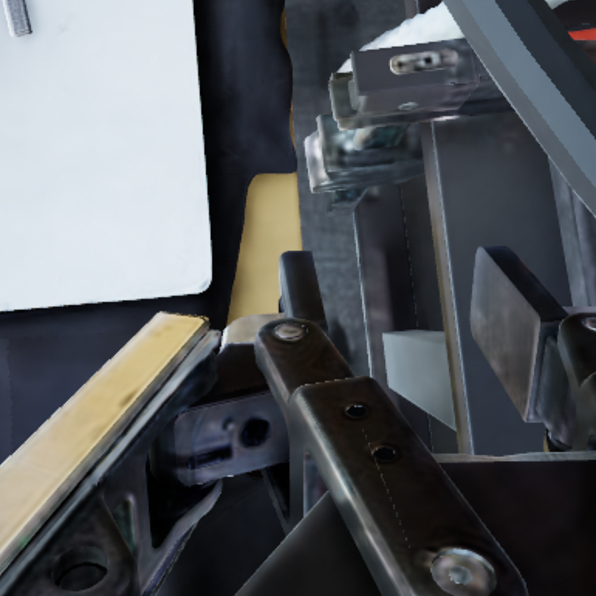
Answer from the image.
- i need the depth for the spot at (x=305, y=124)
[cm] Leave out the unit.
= 111.7
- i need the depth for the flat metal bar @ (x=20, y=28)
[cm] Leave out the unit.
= 34.7
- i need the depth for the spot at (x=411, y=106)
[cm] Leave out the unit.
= 21.7
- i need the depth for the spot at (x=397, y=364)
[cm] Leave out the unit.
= 94.5
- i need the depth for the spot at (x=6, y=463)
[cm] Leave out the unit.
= 8.7
